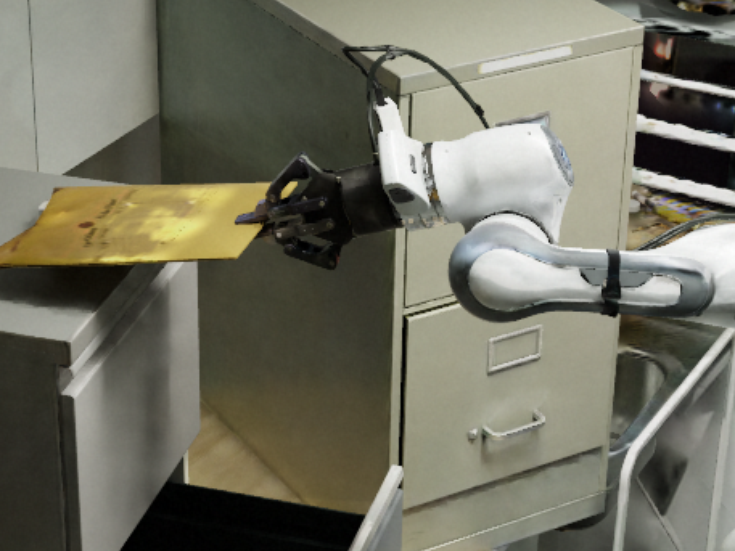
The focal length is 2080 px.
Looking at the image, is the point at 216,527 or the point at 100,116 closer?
the point at 216,527

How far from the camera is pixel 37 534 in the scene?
2285 millimetres

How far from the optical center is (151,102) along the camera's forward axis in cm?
323.2

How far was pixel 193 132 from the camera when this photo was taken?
315.0 centimetres

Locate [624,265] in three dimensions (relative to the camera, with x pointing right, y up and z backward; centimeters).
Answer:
(25.5, 1.0, -206.1)

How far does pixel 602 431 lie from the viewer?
301.9 centimetres

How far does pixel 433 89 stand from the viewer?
2.611 meters

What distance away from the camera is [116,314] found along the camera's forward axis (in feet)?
7.491

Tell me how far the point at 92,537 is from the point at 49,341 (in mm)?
263

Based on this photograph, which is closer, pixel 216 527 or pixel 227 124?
pixel 216 527

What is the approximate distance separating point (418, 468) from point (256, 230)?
745mm

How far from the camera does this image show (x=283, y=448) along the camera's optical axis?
123.14 inches

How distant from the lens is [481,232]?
2.074 m

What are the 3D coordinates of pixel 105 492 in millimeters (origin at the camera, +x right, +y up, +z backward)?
(-292, -242, -2324)

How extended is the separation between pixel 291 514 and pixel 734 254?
2.521 feet

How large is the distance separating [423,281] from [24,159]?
0.626m

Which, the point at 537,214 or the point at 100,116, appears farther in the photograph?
the point at 100,116
